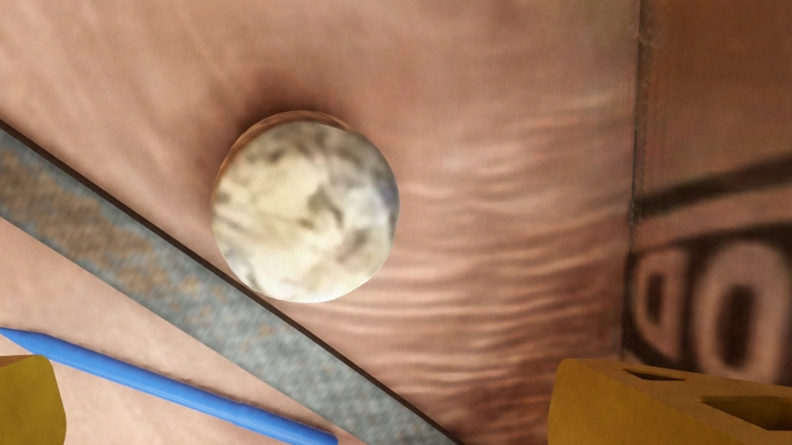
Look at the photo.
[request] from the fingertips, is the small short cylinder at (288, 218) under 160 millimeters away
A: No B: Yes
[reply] B
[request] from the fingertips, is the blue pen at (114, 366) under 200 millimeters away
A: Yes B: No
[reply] A
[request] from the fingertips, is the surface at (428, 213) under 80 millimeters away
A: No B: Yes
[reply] A
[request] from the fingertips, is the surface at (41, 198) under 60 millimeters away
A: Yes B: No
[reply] B
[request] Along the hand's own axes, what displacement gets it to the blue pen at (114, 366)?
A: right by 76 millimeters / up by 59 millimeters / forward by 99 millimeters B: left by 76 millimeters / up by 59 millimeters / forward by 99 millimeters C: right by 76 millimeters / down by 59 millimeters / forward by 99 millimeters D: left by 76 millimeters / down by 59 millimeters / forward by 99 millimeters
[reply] D
